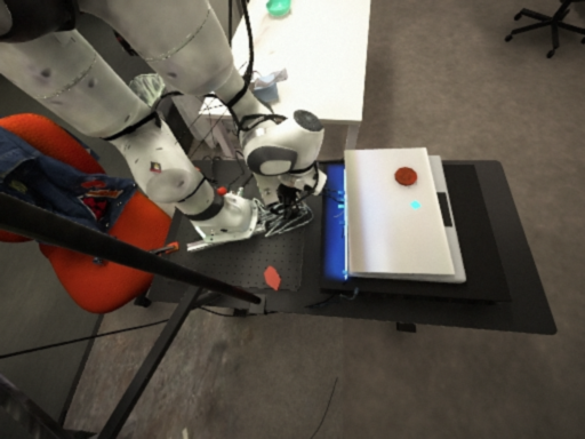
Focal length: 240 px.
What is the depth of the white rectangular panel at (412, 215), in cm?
67.1
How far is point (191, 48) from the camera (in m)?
0.28
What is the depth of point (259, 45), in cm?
132.4
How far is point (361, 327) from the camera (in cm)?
134.3
